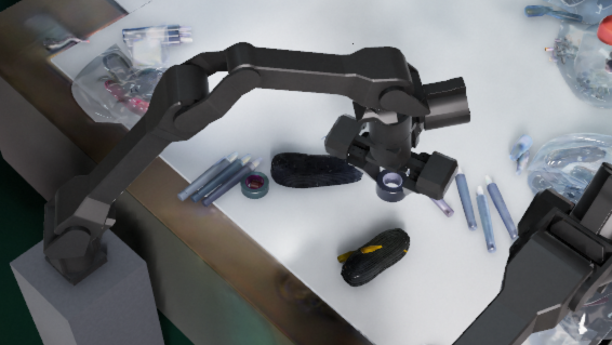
Quick one: depth of the yellow tipped cable seen at (388, 250)?
[a] 4.5 feet
[b] 2.1 feet
-> a
How far is the spot at (602, 132) away from the clear bag seen at (566, 55)?
[a] 0.6 feet
[b] 0.3 feet
-> a
Camera-to-dark blue pen seen at (469, 215) range?
[a] 4.7 feet
[b] 8.5 feet
-> a
Tell me the distance from the camera to the clear bag seen at (566, 55).
[a] 24.1 feet
[b] 11.5 feet
[c] 50.6 feet
[d] 5.5 feet
-> d
How far off is the spot at (12, 330) from the yellow tipped cable seen at (388, 250)?
[a] 2.5 feet
[b] 1.3 feet
-> a
What's the camera's distance to the spot at (196, 27)?
[a] 24.7 feet
[b] 5.6 feet
[c] 11.8 feet
-> b
